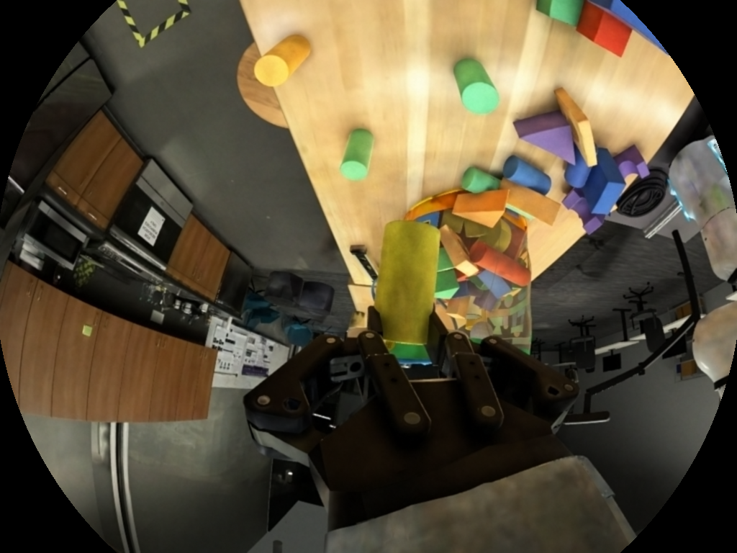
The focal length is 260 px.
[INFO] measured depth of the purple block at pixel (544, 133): 23.1 cm.
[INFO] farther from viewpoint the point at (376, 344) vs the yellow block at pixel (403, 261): The yellow block at pixel (403, 261).
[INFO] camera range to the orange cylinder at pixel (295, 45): 18.4 cm.
